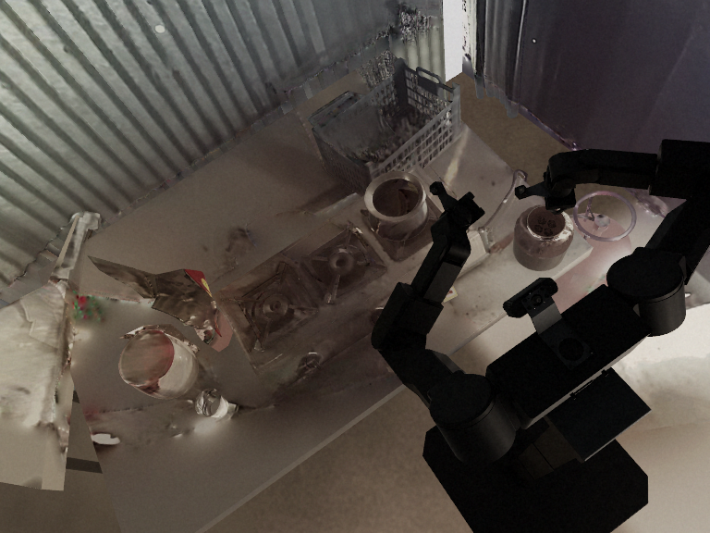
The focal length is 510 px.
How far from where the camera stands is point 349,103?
1.780 metres

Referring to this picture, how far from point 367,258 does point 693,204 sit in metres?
0.852

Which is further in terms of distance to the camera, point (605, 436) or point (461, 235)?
point (461, 235)

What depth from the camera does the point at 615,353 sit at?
0.859 meters

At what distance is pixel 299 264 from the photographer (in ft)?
5.098

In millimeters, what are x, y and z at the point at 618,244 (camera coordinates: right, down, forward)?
(980, -81, 1911)

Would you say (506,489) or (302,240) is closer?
(302,240)

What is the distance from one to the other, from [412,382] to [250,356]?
0.573 m

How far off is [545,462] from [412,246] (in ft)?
2.256

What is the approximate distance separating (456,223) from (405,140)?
77.7 centimetres

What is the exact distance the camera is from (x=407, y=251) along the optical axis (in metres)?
1.563

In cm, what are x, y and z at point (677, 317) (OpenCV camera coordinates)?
(57.2, 9.1, 91.1)

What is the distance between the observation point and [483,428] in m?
0.846

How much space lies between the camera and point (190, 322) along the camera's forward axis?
56.11 inches

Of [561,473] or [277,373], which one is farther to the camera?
[561,473]

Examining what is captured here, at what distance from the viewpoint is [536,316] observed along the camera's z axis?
879 millimetres

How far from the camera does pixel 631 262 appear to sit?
946mm
